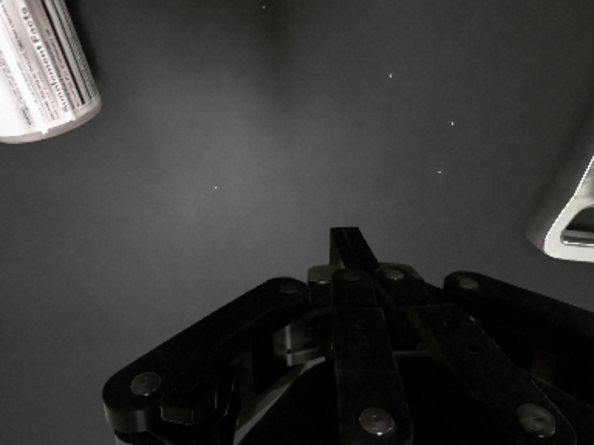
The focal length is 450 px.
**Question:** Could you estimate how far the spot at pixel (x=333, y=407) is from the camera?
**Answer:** It's 8 cm away.

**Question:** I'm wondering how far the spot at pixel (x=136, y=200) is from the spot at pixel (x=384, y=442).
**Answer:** Somewhere around 22 cm.

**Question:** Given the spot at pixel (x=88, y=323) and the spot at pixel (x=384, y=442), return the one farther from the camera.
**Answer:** Probably the spot at pixel (x=88, y=323).

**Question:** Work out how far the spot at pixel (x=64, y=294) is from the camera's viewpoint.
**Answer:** 28 cm.

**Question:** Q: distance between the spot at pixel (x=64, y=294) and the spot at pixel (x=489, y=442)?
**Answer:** Around 28 cm.

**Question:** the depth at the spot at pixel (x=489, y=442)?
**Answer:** I'd say 8 cm.

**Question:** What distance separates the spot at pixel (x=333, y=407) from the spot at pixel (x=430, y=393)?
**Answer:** My estimate is 2 cm.

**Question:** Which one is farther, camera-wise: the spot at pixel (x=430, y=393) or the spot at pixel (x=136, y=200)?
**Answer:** the spot at pixel (x=136, y=200)

